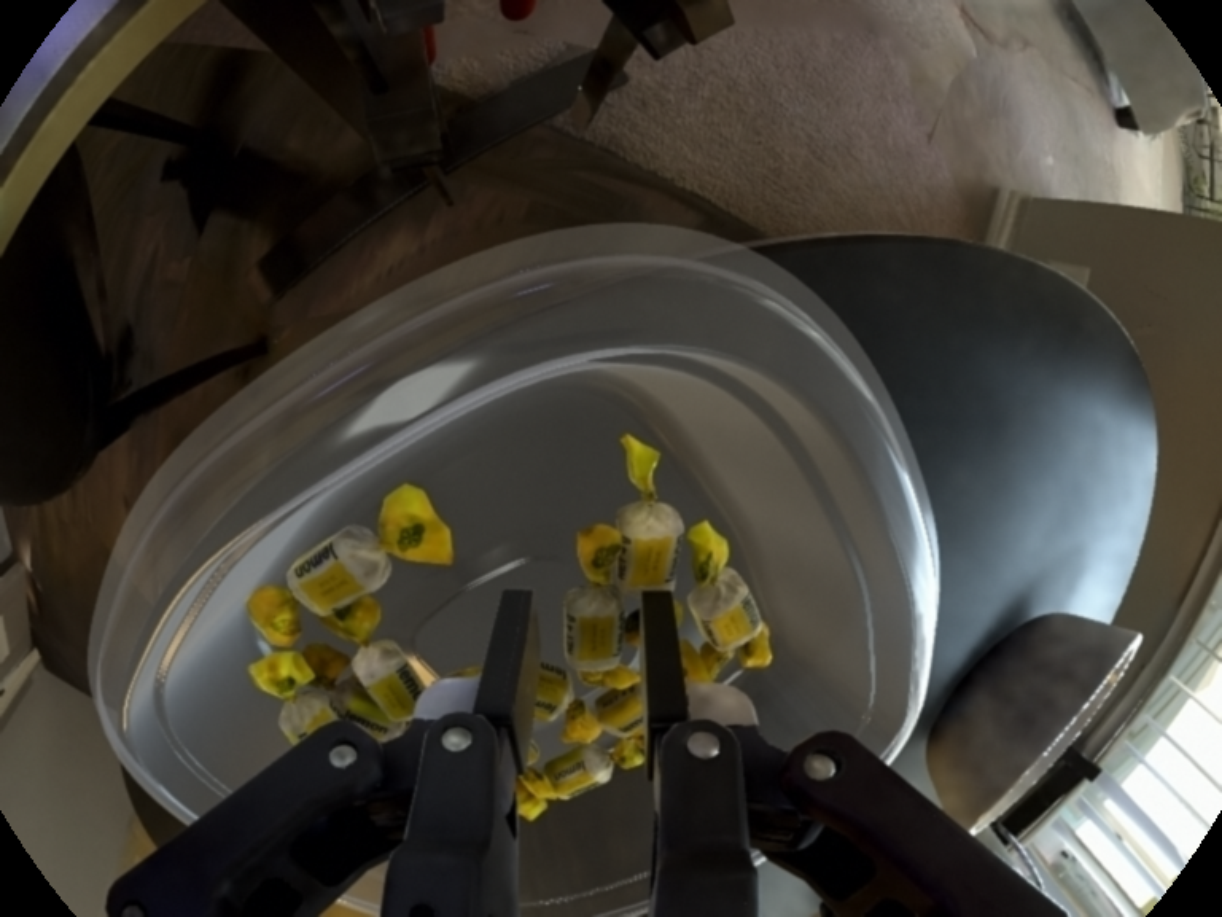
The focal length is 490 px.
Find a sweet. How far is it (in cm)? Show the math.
Pixel: (595, 616)
Opposite edges: (565, 612), (623, 604)
Size in the image = √((623 - 565)² + (612 - 604)²) = 59 px
True size ≈ 1.4 cm
Depth = focal length × true size / size in the image = 490 × 1.4 / 59 = 11.6 cm
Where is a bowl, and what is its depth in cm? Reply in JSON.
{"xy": [980, 726], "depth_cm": 17.1}
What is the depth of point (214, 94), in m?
0.48
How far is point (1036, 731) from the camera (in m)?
0.14
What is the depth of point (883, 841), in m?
0.04
